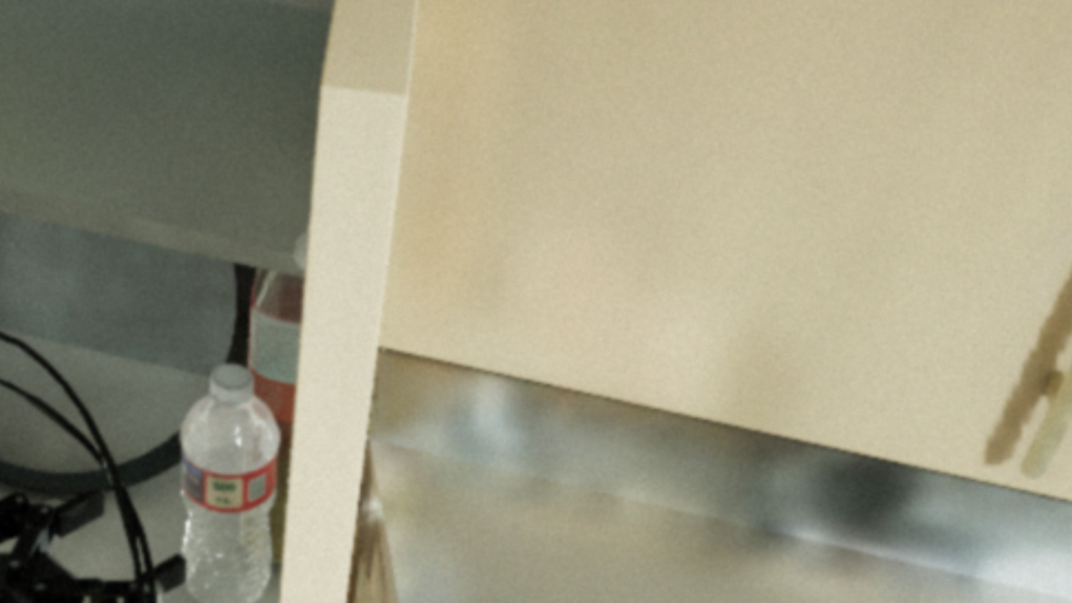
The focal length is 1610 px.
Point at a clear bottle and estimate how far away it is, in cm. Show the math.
Pixel: (242, 537)
Edges: (183, 501), (274, 501)
Size in pixels = 274 - 183 = 91 px
True size ≈ 6.1 cm
Depth = focal length · true size / size in pixels = 1610 · 6.1 / 91 = 107.9 cm
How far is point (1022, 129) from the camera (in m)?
0.719
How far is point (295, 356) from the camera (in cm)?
104.8
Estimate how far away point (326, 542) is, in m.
0.440
